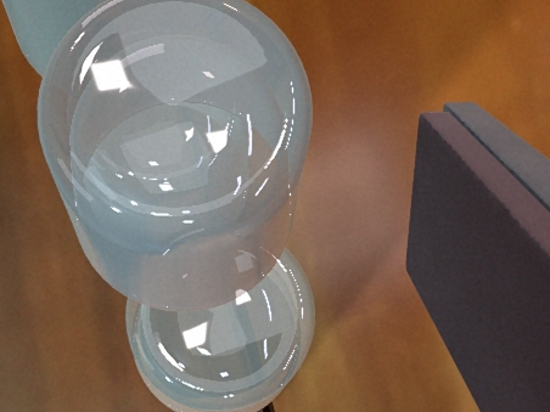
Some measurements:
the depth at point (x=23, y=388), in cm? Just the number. 24.5
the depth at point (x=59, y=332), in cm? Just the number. 24.9
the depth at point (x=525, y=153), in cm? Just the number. 8.0
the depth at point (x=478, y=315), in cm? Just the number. 7.6
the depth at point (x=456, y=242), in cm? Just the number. 8.2
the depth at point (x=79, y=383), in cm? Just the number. 24.6
